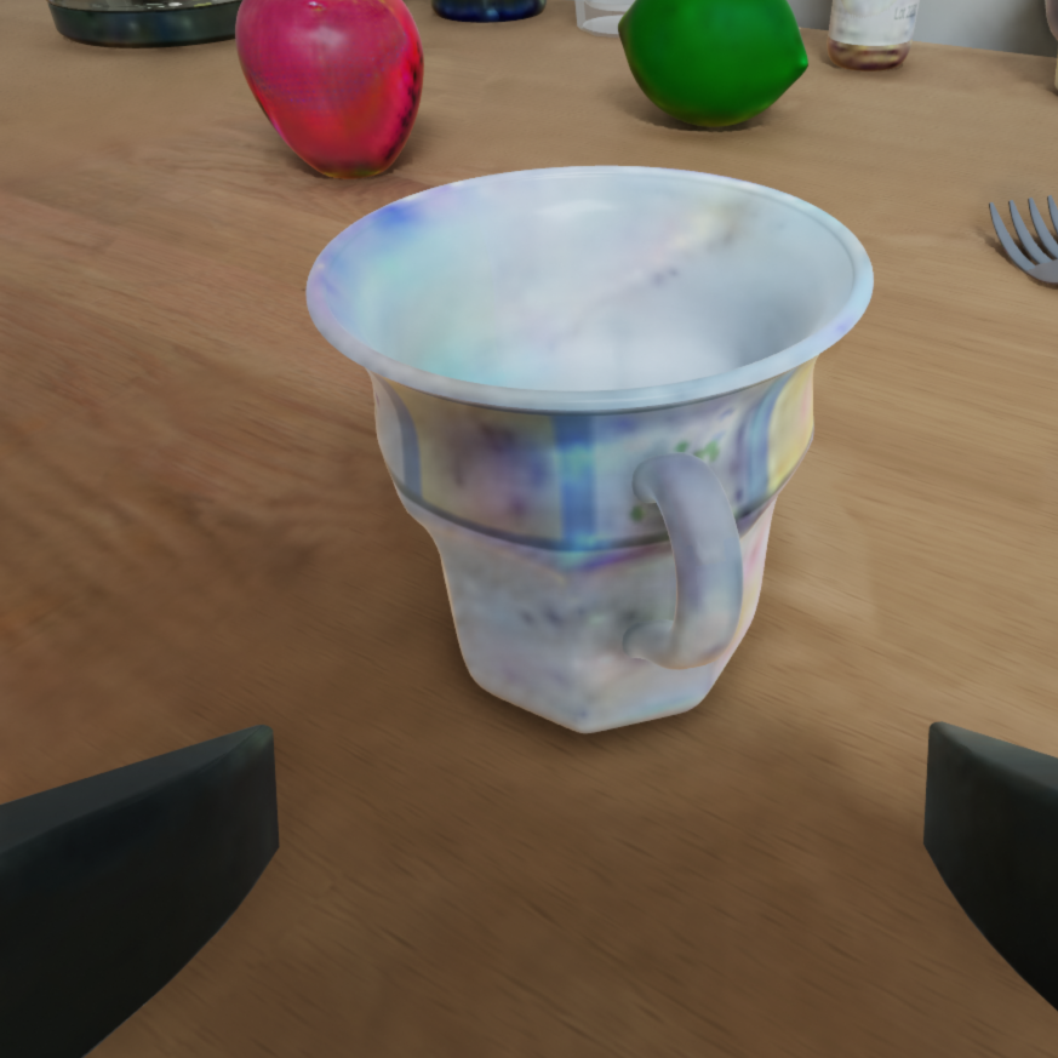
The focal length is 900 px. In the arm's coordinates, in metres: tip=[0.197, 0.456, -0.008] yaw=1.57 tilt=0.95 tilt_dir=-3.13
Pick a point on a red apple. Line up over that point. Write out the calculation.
Red apple: pixel (343, 124)
Where the gripper would land: (607, 945)
Offset right in the image ~ -0.111 m
Offset up in the image ~ 0.333 m
Image right, in the arm's axes = (cos(yaw), sin(yaw)) = (cos(1.57), sin(1.57)) = (0.001, 1.000)
Image up, in the arm's axes = (-sin(yaw), cos(yaw)) = (-1.000, 0.001)
Move = offset right * image right + offset up * image up = -0.111 * (0.001, 1.000) + 0.333 * (-1.000, 0.001) = (-0.333, -0.111) m
New position = tip + move = (0.197, 0.456) + (-0.333, -0.111) = (-0.136, 0.345) m
Length of the move = sqrt((-0.333)**2 + (-0.111)**2) = 0.351 m
Already lined up (within 0.02 m)? 0.351 >= 0.02, so no
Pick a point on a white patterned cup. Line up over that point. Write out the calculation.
White patterned cup: pixel (604, 371)
Where the gripper would land: (607, 945)
Offset right in the image ~ -0.002 m
Offset up in the image ~ 0.101 m
Image right, in the arm's axes = (cos(yaw), sin(yaw)) = (cos(1.57), sin(1.57)) = (0.001, 1.000)
Image up, in the arm's axes = (-sin(yaw), cos(yaw)) = (-1.000, 0.001)
Move = offset right * image right + offset up * image up = -0.002 * (0.001, 1.000) + 0.101 * (-1.000, 0.001) = (-0.101, -0.002) m
New position = tip + move = (0.197, 0.456) + (-0.101, -0.002) = (0.096, 0.454) m
Length of the move = sqrt((-0.101)**2 + (-0.002)**2) = 0.101 m
Already lined up (within 0.02 m)? 0.101 >= 0.02, so no
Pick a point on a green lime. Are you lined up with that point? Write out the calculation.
Green lime: pixel (716, 72)
Where the gripper would land: (607, 945)
Offset right in the image ~ 0.044 m
Offset up in the image ~ 0.395 m
Image right, in the arm's axes = (cos(yaw), sin(yaw)) = (cos(1.57), sin(1.57)) = (0.001, 1.000)
Image up, in the arm's axes = (-sin(yaw), cos(yaw)) = (-1.000, 0.001)
Move = offset right * image right + offset up * image up = 0.044 * (0.001, 1.000) + 0.395 * (-1.000, 0.001) = (-0.395, 0.044) m
New position = tip + move = (0.197, 0.456) + (-0.395, 0.044) = (-0.198, 0.500) m
Length of the move = sqrt((-0.395)**2 + 0.044**2) = 0.397 m
Lined up (within 0.02 m)? 0.397 >= 0.02, so no
